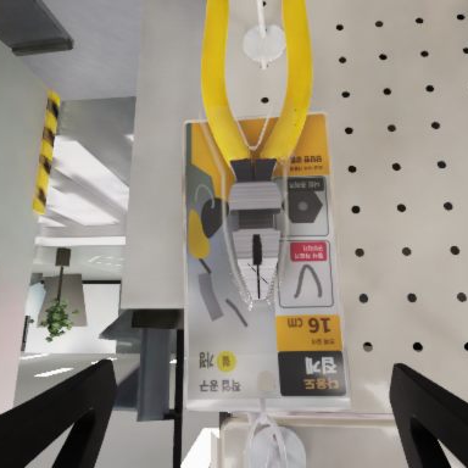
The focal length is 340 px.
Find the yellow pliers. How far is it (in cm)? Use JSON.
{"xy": [258, 265], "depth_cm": 14.4}
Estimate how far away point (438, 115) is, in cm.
23.7
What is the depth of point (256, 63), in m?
0.26
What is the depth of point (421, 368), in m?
0.20
